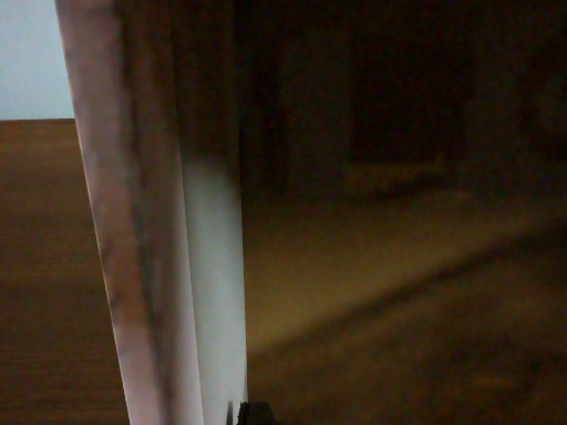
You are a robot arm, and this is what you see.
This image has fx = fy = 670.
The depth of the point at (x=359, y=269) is 16.2cm.
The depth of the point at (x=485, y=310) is 17.3cm.
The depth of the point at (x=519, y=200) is 15.3cm.
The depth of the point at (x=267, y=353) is 17.8cm.
